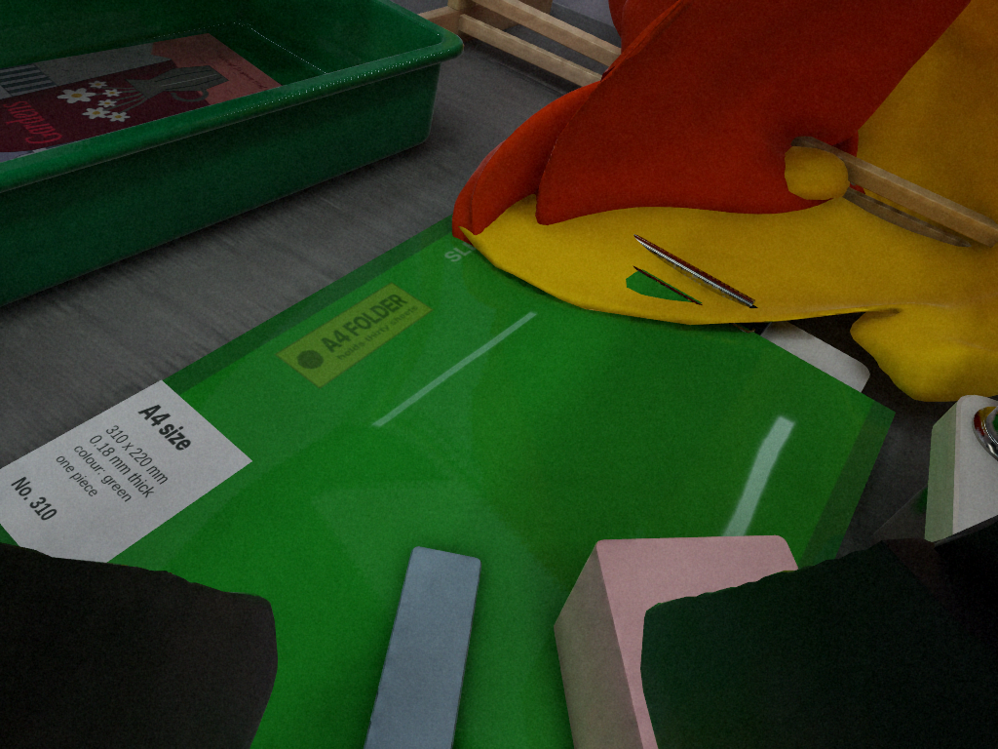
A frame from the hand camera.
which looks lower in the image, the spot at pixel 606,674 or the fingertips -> The spot at pixel 606,674 is lower in the image.
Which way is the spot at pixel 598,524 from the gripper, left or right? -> That's right.
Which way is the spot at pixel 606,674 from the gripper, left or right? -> That's right.
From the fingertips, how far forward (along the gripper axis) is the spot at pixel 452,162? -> About 0.404 m.
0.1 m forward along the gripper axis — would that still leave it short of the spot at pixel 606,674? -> No.
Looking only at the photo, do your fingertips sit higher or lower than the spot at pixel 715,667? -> In the photo, the fingertips appear higher than the spot at pixel 715,667.
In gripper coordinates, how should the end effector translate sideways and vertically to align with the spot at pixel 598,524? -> Move 0.045 m right and 0.085 m down.
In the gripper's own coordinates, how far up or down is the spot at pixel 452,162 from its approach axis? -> Move 0.035 m up.
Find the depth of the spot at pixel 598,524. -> Maybe 0.259 m.
